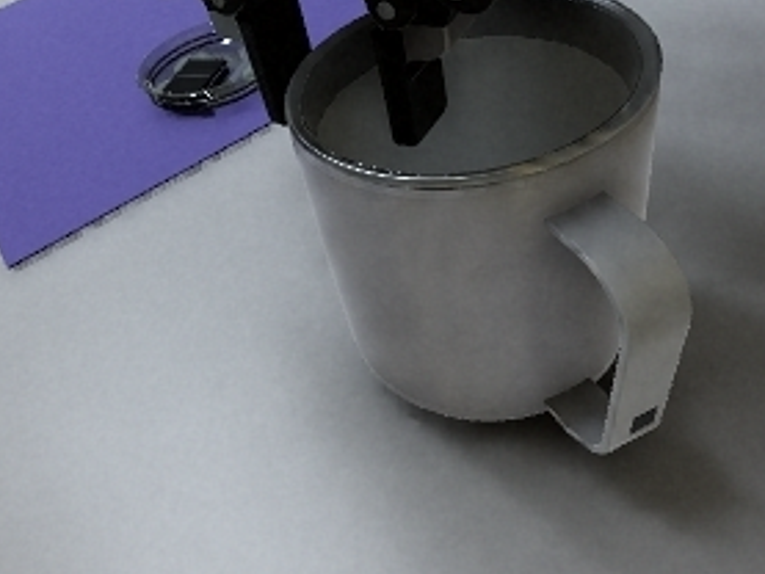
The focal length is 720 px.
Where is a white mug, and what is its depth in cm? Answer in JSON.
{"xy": [429, 238], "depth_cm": 15.8}
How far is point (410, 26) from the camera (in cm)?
17.4
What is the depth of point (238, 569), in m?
0.197
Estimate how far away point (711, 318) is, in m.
0.217
